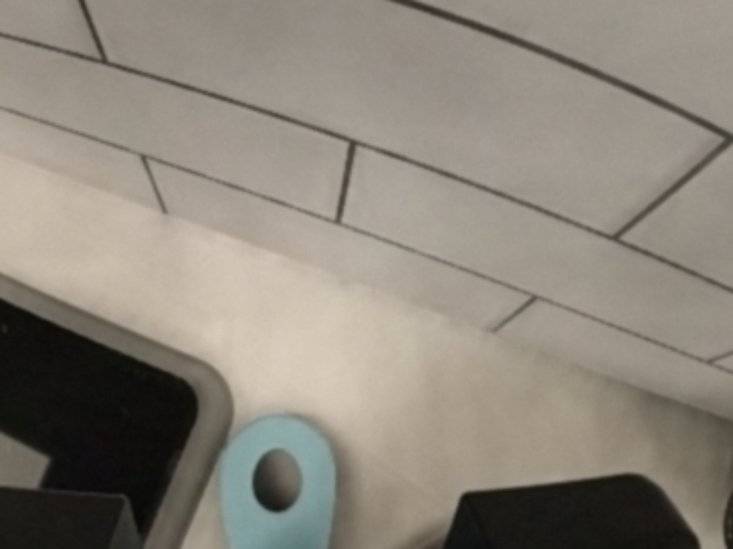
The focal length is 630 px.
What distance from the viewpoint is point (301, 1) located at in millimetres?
79

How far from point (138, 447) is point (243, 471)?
2.9cm

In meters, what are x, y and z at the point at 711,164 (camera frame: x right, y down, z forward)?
(0.050, -0.015, 0.081)

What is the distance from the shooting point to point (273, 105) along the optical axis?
0.348ft

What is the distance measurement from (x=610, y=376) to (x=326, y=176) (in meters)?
0.11

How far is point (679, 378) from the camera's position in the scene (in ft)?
0.53

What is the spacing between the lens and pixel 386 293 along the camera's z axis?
0.583 ft

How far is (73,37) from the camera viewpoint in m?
0.10

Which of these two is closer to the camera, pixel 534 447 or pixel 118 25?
pixel 118 25

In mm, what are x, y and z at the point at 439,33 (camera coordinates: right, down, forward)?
(10, -31, 77)

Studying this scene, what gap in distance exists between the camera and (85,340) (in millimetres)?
158

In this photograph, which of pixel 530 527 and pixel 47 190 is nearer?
pixel 530 527

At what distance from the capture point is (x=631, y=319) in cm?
13.9

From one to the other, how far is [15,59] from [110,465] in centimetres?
10.3

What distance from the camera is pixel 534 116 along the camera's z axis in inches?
3.41

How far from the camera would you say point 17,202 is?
0.563 ft

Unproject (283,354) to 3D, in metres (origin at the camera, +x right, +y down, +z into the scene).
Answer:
(-0.022, 0.022, 0.169)

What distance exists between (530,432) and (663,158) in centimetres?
10.6

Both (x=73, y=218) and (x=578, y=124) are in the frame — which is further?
(x=73, y=218)

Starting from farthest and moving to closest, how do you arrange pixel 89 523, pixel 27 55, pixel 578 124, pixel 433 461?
1. pixel 433 461
2. pixel 27 55
3. pixel 578 124
4. pixel 89 523

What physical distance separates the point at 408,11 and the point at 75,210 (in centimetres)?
13.5

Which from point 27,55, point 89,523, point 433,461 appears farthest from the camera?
point 433,461

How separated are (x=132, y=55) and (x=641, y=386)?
16.4cm
